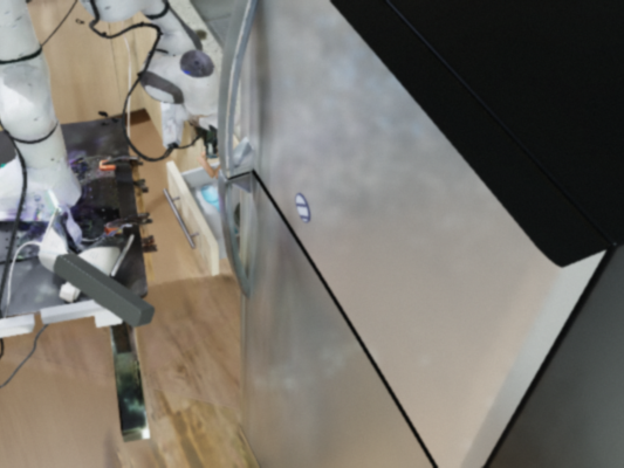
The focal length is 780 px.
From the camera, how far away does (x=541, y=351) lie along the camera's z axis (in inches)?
34.22

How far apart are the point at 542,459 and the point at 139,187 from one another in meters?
1.272

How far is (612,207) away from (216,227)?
1.291m

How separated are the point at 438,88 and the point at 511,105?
0.269 feet

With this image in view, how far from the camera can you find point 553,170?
80.8cm

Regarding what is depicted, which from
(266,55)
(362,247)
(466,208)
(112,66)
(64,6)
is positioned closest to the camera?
(466,208)

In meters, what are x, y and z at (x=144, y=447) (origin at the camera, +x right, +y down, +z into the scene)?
(-0.499, 0.637, 2.336)

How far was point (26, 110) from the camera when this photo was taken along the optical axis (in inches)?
61.74

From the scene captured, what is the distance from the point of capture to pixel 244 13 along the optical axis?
1190 mm

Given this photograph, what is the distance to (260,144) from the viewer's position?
1388 mm

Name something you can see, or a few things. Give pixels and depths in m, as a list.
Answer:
- white vr headset (59, 240): 1.741 m

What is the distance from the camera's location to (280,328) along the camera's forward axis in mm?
1645

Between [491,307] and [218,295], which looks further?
[218,295]

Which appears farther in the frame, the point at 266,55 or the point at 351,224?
the point at 266,55

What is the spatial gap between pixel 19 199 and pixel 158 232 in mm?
1063

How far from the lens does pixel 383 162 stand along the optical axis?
980 mm

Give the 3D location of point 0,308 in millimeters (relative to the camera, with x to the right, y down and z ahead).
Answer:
(-695, 166, 1748)

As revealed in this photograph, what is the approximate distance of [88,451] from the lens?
231.7cm
